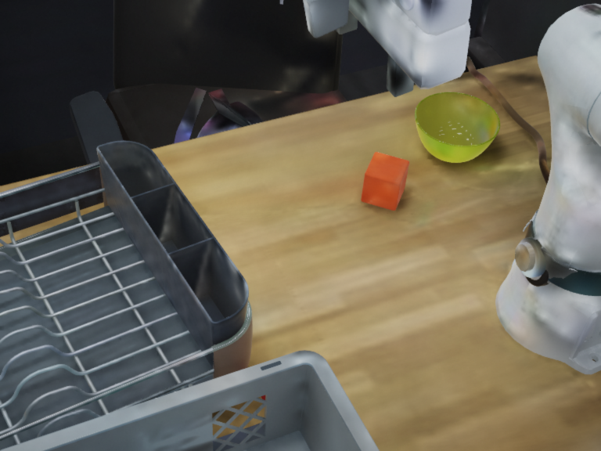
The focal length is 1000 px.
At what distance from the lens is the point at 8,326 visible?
1132 mm

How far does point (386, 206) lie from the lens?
134.4 cm

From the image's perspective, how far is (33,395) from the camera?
3.515ft

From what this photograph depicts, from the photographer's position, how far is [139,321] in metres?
1.128

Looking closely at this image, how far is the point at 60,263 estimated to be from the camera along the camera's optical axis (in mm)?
1198

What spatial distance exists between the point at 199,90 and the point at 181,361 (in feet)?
2.531

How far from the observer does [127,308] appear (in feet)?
3.715

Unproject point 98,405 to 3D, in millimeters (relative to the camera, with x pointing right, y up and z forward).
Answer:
(-216, -192, 1064)

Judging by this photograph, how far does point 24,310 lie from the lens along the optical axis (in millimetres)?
1148

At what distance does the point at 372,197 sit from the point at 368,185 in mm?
20

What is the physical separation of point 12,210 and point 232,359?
0.344m

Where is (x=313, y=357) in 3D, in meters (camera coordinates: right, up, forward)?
(0.013, -0.134, 1.017)

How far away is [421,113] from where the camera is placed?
1.437 meters

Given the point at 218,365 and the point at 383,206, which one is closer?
the point at 218,365

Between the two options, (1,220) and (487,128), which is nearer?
(1,220)

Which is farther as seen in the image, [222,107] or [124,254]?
[222,107]

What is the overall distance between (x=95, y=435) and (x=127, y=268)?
278 millimetres
